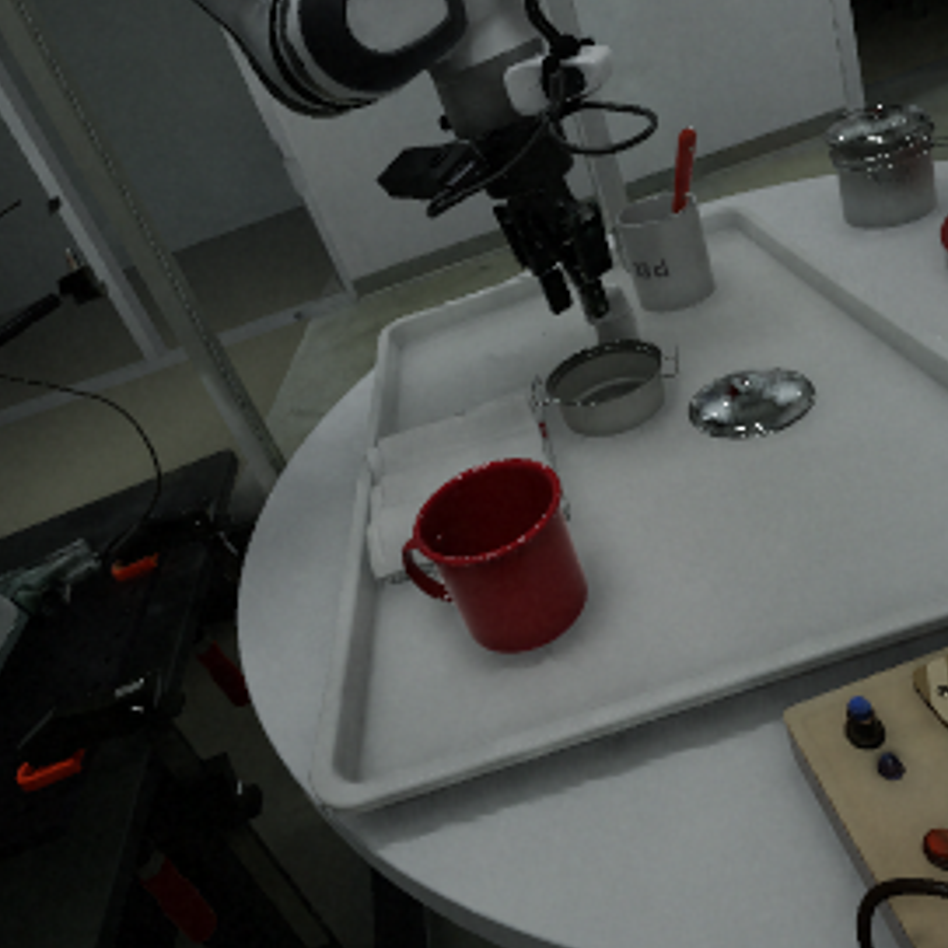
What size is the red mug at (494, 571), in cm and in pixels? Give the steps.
Actual size ~ 11.4 cm
Opposite edges: (467, 469), (517, 654)
Apparent size = sqrt((517 - 467)**2 + (654 - 469)**2) = 192 px
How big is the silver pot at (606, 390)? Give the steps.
Actual size ~ 10.0 cm
Opposite edges: (546, 388), (664, 388)
Apparent size = 664 - 546 = 118 px
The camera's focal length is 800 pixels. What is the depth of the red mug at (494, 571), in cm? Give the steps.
Depth = focal length * actual size / apparent size = 800 * 11.4 / 192 = 47.5 cm
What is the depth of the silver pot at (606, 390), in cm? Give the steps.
Depth = focal length * actual size / apparent size = 800 * 10.0 / 118 = 67.8 cm
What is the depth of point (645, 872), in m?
0.34
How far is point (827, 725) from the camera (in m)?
0.34
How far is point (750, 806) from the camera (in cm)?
35.4
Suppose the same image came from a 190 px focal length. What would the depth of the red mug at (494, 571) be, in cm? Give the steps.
Depth = focal length * actual size / apparent size = 190 * 11.4 / 192 = 11.3 cm
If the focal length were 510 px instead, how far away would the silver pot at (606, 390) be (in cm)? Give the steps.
Depth = focal length * actual size / apparent size = 510 * 10.0 / 118 = 43.2 cm
